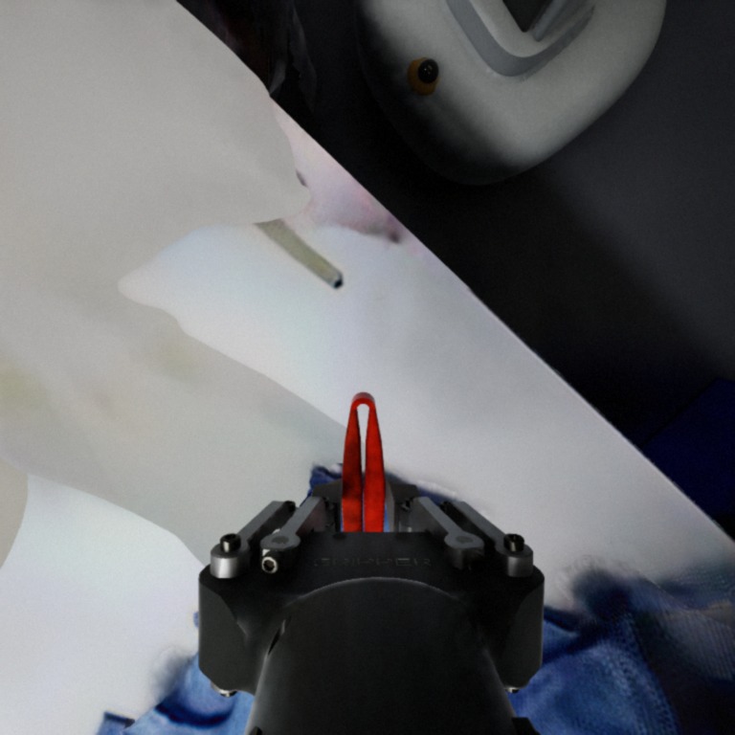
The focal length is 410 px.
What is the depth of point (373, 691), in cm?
5.7
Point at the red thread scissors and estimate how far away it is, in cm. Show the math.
Location: (375, 508)
Opposite edges: (342, 462), (383, 462)
Span in the image = 383 - 342 = 41 px
Actual span ≈ 2.1 cm
Distance from the camera = focal length · actual span / span in the image = 410 · 2.1 / 41 = 21.0 cm
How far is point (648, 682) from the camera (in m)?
0.309
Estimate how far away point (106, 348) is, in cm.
27.5
